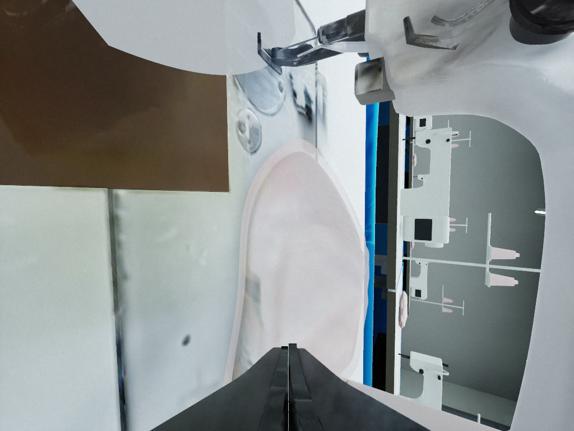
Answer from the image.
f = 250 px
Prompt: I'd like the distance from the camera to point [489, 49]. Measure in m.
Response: 0.082 m

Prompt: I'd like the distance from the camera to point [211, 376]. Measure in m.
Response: 0.122 m

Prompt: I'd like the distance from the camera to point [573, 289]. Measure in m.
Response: 0.088 m

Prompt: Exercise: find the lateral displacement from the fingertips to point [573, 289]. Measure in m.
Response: 0.102 m to the right

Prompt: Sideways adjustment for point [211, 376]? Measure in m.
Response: 0.038 m to the left

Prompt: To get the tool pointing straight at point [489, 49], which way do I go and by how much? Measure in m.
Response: 0.067 m to the right and 0.104 m up

